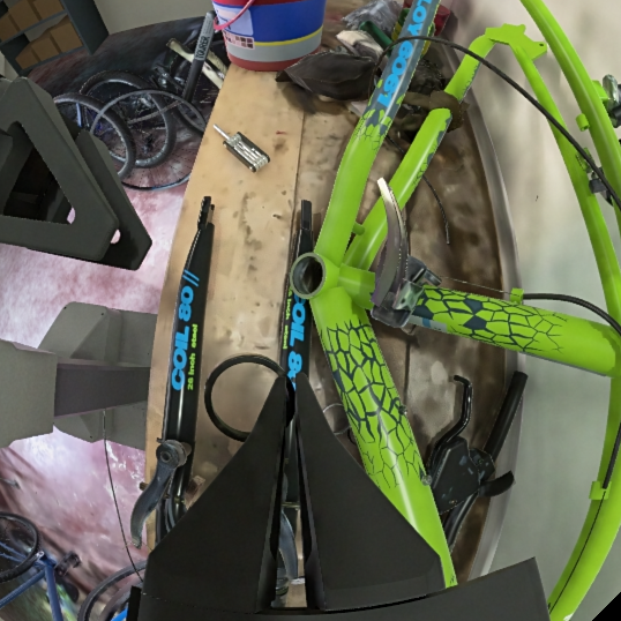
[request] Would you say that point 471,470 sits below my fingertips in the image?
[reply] yep
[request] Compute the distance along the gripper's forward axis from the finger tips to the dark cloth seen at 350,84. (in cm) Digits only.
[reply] 34.9
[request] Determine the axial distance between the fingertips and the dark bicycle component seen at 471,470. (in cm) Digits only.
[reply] 3.6
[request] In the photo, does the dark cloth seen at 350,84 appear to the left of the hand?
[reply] nope
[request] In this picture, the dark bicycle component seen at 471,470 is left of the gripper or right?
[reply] right
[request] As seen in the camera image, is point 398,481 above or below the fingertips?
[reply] below
